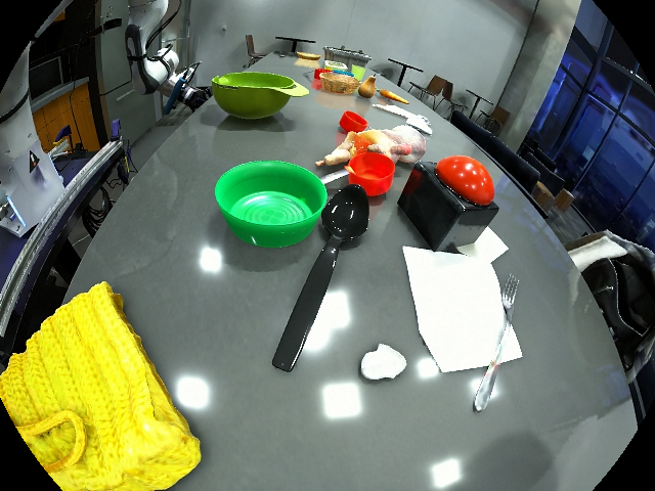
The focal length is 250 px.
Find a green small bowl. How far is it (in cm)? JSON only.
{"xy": [278, 193], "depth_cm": 31.9}
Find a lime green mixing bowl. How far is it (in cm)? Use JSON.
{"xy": [249, 98], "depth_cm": 41.1}
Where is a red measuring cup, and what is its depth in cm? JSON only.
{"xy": [378, 169], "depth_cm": 38.9}
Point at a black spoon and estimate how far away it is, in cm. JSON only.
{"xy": [346, 214], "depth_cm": 30.2}
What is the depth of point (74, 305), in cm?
13.0
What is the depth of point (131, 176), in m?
1.619
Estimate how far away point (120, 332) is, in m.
0.138
